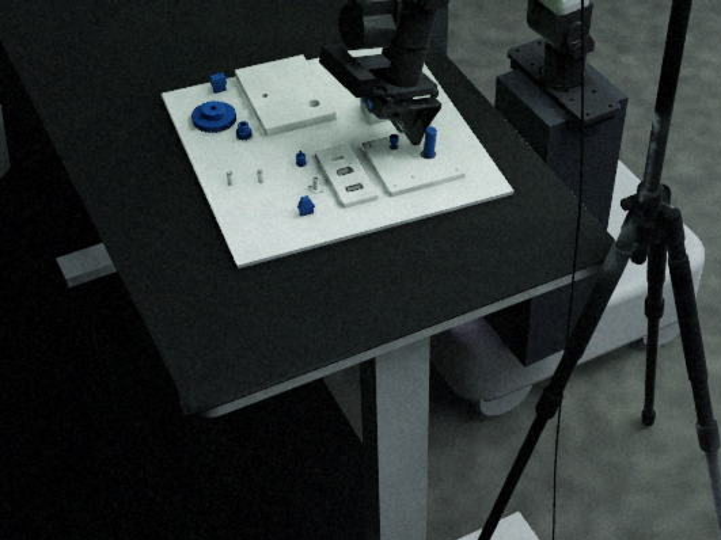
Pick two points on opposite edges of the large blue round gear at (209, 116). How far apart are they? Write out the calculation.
Actual span ≈ 6.2 cm
Endpoints: (191, 116), (235, 116)
Apparent span = 235 - 191 = 44 px
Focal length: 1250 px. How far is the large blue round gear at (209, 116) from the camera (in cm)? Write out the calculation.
Distance = focal length × actual span / apparent span = 1250 × 6.2 / 44 = 176.1 cm
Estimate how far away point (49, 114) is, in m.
1.777
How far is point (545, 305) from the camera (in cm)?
207.1
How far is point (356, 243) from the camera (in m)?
1.605
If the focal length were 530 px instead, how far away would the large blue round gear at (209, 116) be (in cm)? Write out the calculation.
Distance = focal length × actual span / apparent span = 530 × 6.2 / 44 = 74.7 cm
